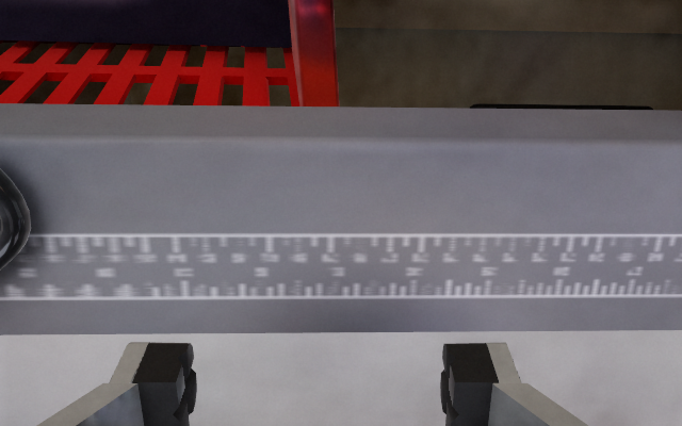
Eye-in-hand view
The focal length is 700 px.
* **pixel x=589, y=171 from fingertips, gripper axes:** right 8.6 cm, then up 2.2 cm, then forward 7.1 cm
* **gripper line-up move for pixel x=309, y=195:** left 0.5 cm, then up 1.5 cm
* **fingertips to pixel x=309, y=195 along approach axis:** 6.7 cm
